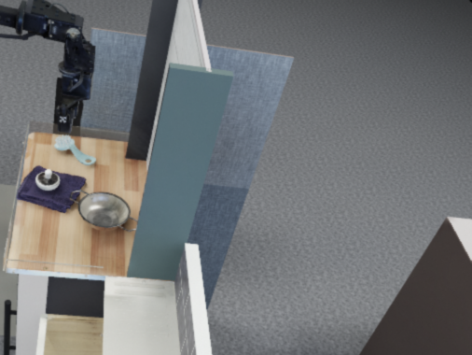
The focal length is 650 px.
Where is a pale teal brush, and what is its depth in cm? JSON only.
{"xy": [62, 142], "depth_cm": 134.1}
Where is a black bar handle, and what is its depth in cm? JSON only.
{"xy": [6, 306], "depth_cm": 118.9}
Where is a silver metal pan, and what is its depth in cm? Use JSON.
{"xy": [117, 211], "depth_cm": 122.5}
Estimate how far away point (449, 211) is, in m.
2.495
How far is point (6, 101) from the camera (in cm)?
248.3
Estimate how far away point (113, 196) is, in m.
1.225
